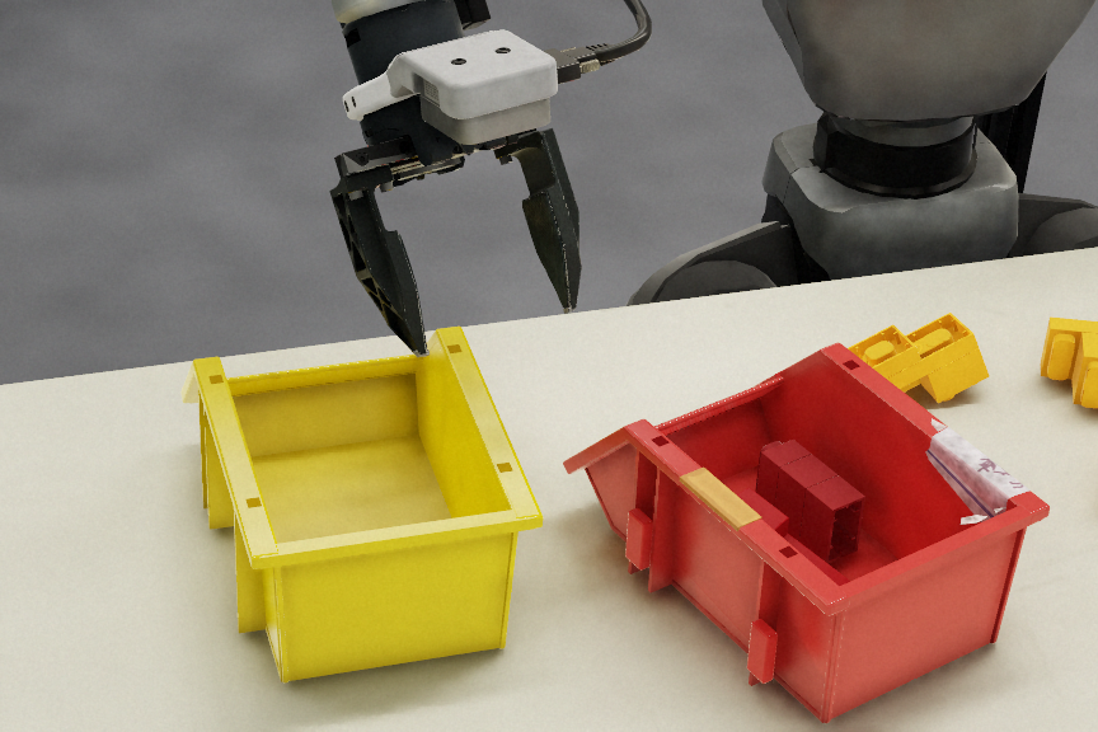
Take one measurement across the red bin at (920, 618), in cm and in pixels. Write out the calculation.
Physical size: about 13.2 cm
Edges: (713, 622), (918, 403)
Size in the image = sqrt((918 - 713)^2 + (622 - 403)^2) = 300 px
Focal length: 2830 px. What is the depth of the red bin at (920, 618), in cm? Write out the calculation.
Distance = focal length * physical size / size in the image = 2830 * 13.2 / 300 = 124.5 cm
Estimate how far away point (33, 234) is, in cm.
282.8
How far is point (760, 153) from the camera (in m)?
3.037
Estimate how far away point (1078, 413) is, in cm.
137.1
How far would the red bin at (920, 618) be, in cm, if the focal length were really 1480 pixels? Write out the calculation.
Distance = focal length * physical size / size in the image = 1480 * 13.2 / 300 = 65.1 cm
